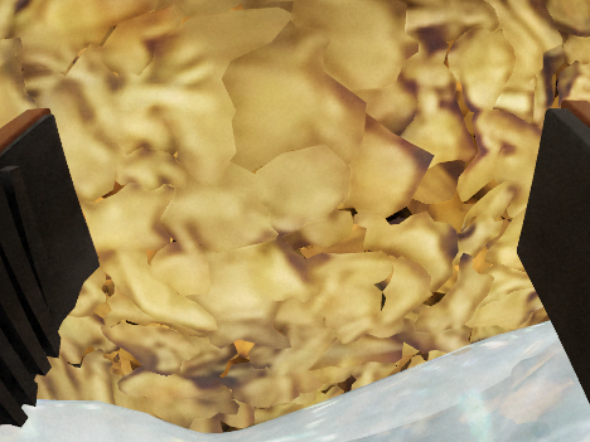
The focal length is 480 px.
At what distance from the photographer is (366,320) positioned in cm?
17.4

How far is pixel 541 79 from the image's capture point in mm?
169

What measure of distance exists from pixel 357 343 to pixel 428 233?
0.212ft

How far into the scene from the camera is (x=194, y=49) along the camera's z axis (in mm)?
120

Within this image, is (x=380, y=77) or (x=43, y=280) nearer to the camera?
(x=43, y=280)

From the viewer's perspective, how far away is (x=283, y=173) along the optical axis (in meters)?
0.142

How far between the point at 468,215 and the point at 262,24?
0.106 m

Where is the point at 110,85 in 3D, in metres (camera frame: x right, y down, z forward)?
(-0.054, -0.037, 0.127)

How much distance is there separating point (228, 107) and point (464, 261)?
96 mm

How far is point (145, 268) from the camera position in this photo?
0.523ft

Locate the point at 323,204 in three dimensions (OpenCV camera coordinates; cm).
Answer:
(0.9, -0.5, 15.1)

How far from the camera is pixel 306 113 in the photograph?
0.137 meters

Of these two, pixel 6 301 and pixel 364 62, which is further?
pixel 364 62

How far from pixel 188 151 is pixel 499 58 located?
4.42 inches

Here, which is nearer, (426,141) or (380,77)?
(380,77)

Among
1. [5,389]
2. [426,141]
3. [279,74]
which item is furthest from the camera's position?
[426,141]

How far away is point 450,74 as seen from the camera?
0.160m

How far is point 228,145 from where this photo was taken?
0.134m

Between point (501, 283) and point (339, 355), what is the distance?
2.95 inches

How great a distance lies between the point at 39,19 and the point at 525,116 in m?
0.175

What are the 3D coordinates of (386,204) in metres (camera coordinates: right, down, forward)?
(0.032, -0.006, 0.166)

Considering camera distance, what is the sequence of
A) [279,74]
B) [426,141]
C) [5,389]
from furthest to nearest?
[426,141] → [279,74] → [5,389]

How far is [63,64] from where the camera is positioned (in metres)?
0.133
